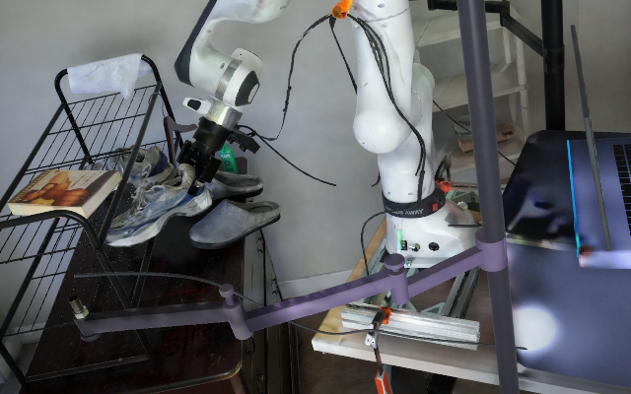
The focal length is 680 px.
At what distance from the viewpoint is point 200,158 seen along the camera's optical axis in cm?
156.3

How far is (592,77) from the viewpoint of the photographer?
2302 mm

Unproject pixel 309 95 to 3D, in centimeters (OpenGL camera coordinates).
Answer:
(-2.2, 34.6, -230.2)

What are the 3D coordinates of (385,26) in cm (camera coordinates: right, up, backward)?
(12.4, 30.2, -119.8)

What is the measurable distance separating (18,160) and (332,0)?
123.6 centimetres

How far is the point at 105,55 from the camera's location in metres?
2.21

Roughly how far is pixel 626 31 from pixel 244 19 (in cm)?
147.4

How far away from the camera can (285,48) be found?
7.260 ft

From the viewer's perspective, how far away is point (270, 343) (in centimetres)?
192.4

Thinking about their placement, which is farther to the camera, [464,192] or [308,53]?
[308,53]

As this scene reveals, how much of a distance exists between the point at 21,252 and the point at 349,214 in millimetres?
1271

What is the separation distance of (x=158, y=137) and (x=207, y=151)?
873 mm

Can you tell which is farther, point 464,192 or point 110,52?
point 110,52

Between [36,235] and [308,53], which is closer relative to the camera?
[308,53]

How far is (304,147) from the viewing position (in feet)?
7.90

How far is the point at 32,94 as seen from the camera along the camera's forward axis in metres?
2.27

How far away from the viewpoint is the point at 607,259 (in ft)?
3.48

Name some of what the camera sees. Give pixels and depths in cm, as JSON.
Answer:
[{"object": "white cloth", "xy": [97, 76], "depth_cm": 189.9}, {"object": "grey slipper", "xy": [209, 232], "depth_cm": 171.5}, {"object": "open laptop computer", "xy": [592, 205], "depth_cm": 115.9}, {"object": "sneaker", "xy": [152, 198], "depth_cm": 153.1}, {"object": "black wire rack", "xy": [116, 199], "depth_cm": 140.0}, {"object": "clothes hanger", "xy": [169, 128], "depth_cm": 188.2}]
